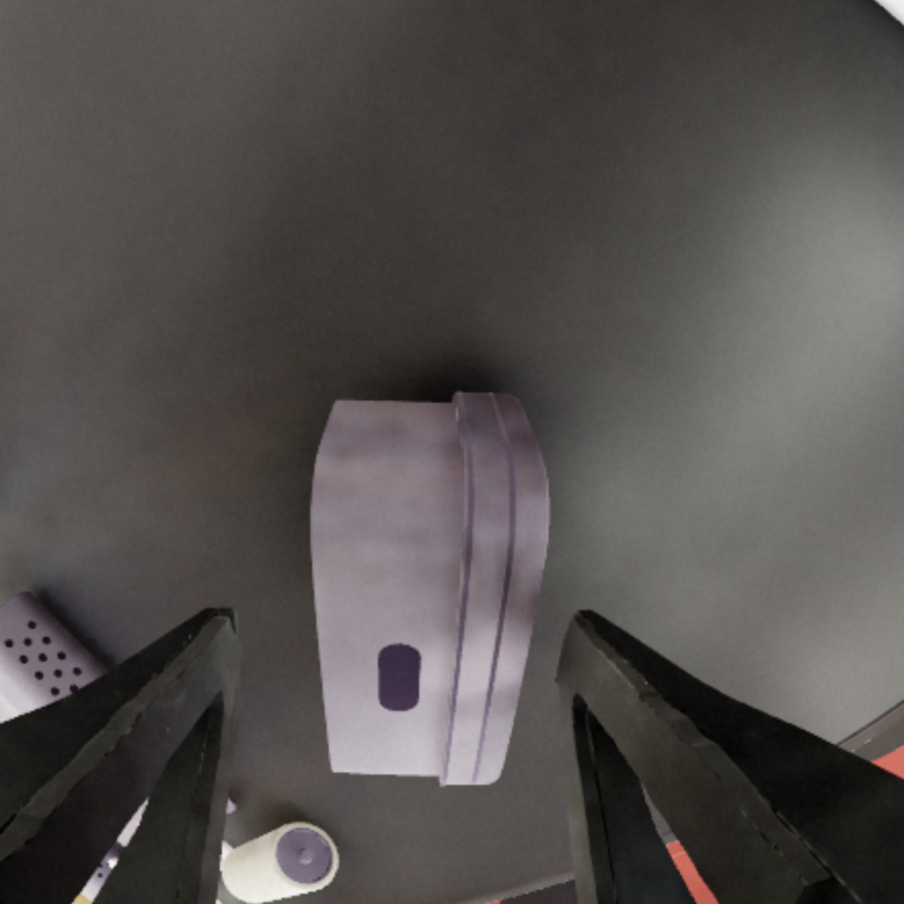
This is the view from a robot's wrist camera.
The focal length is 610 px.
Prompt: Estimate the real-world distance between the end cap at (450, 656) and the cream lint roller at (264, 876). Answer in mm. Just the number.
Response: 185

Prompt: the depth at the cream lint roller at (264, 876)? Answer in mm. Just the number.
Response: 188

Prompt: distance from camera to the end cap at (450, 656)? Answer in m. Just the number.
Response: 0.088

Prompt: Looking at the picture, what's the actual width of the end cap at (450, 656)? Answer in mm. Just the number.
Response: 31

